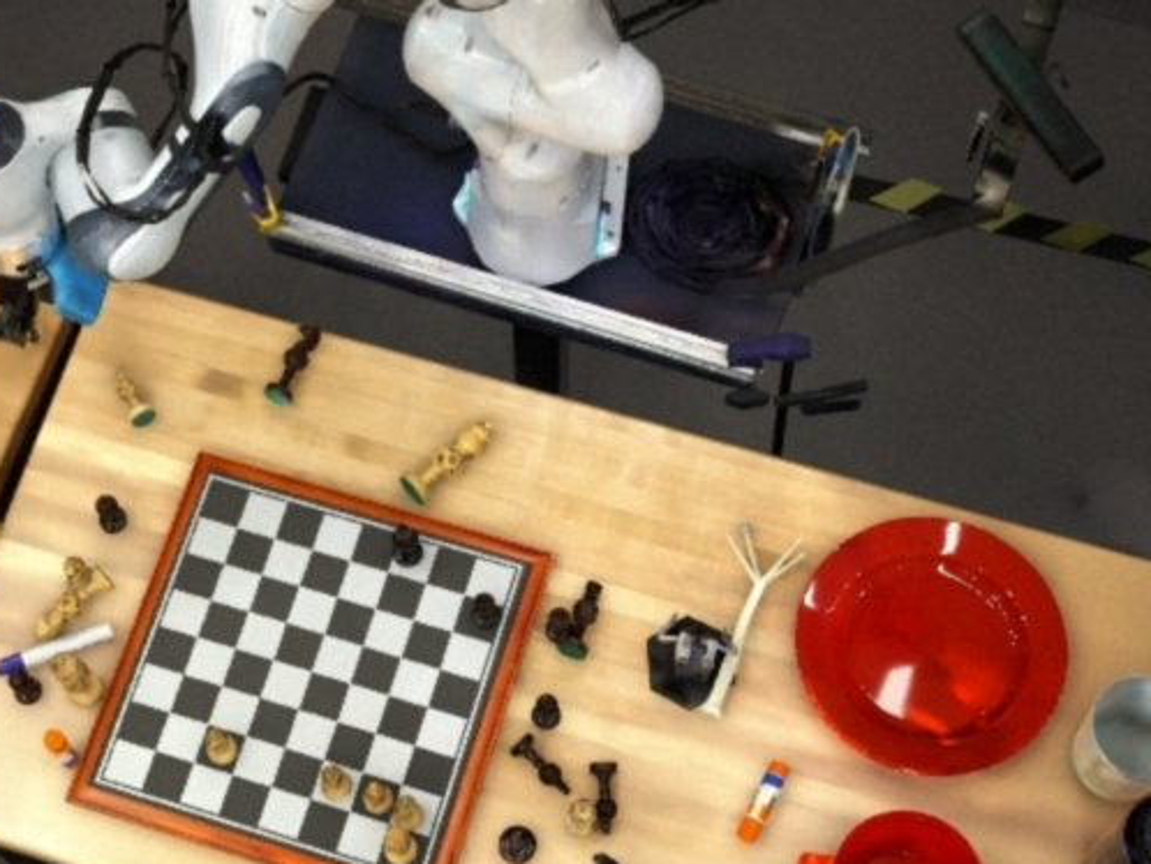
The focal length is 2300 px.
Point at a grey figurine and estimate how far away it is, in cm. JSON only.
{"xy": [692, 673], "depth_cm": 219.9}
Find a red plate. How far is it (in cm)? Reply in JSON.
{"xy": [923, 659], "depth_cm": 221.7}
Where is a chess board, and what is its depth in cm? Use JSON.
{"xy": [377, 657], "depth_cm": 223.4}
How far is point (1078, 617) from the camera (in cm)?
222.8
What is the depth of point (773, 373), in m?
3.38
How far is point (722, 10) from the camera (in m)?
3.58
